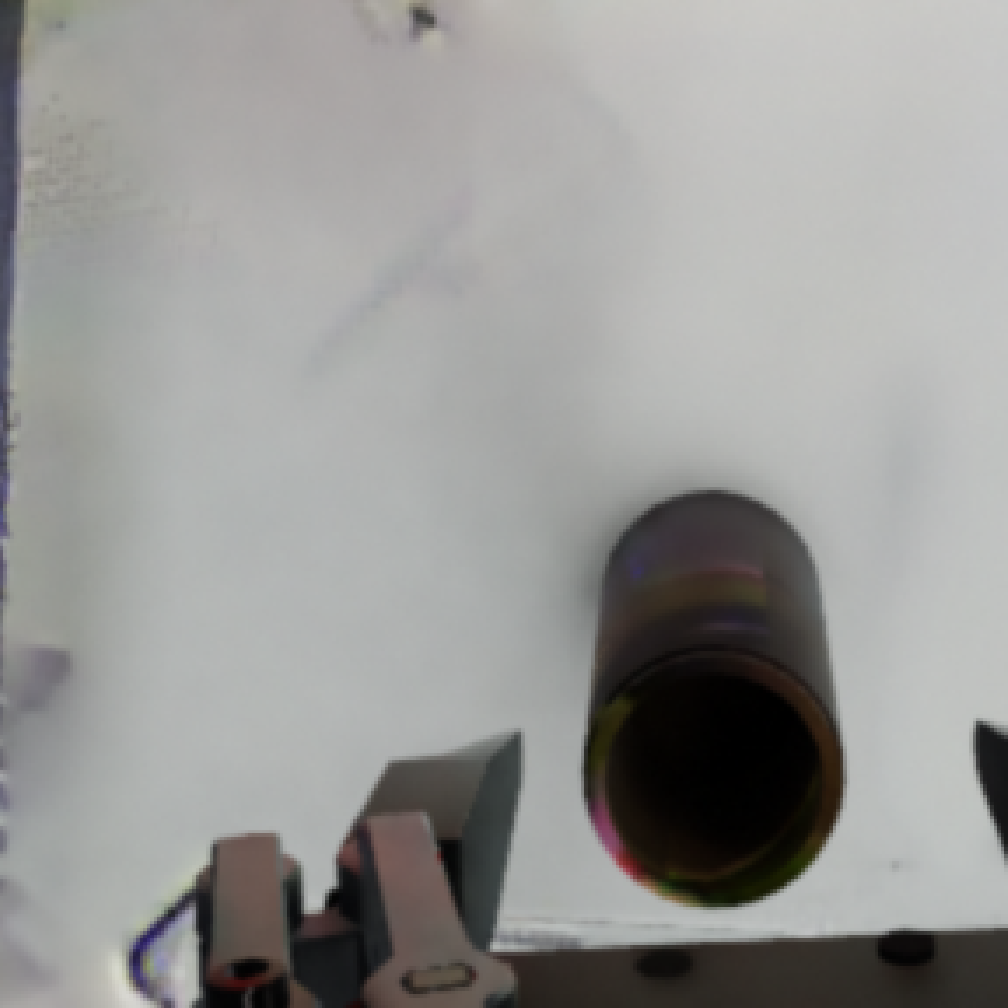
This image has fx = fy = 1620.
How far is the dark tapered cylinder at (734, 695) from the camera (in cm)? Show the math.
Real size ≈ 4.5 cm
Edges: (588, 712), (832, 685)
Apparent size = sqrt((832 - 588)^2 + (712 - 685)^2) = 245 px
Depth = focal length * real size / apparent size = 1620 * 4.5 / 245 = 29.8 cm
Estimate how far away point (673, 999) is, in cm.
12.7
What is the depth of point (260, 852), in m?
0.142
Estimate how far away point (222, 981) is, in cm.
11.0
